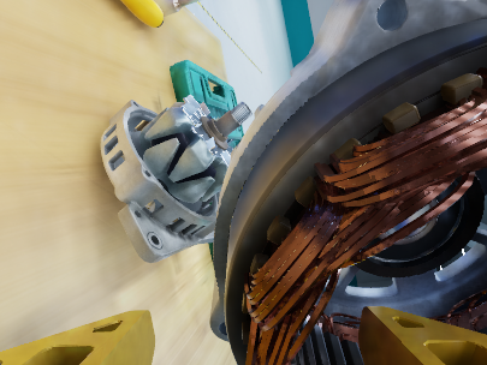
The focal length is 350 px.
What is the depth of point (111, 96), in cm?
35.0
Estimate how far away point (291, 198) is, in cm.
6.7
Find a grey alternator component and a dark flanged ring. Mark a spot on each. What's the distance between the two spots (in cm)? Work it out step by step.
Grey alternator component: at (147, 177), depth ~ 27.2 cm
Dark flanged ring: at (219, 141), depth ~ 31.7 cm
Gap across the image ~ 6.5 cm
Depth gap = 31.7 - 27.2 = 4.5 cm
Distance = sqrt(gap across the image**2 + depth gap**2) = sqrt(6.5**2 + 4.5**2) = 7.9 cm
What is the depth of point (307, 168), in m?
0.064
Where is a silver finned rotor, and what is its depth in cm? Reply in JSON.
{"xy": [202, 109], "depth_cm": 34.2}
